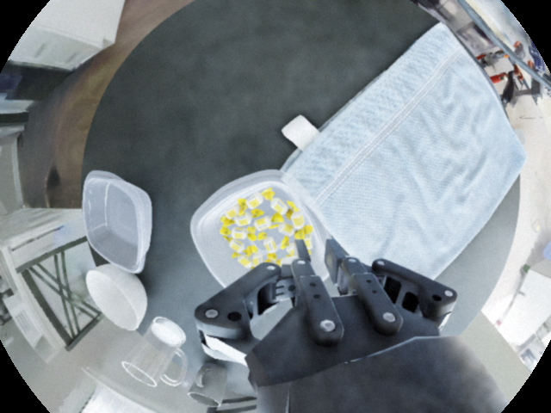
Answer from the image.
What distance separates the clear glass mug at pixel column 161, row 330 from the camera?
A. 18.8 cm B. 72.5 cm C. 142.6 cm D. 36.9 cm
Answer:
D
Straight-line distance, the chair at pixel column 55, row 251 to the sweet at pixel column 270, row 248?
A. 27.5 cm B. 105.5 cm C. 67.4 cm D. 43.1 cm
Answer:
B
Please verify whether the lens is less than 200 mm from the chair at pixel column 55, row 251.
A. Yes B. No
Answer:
B
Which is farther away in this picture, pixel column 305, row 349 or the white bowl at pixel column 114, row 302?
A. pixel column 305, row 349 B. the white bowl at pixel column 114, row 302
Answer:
B
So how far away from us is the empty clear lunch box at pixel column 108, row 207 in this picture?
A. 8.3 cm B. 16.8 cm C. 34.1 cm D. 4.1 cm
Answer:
C
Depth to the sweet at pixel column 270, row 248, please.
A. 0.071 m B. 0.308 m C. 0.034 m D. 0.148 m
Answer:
B
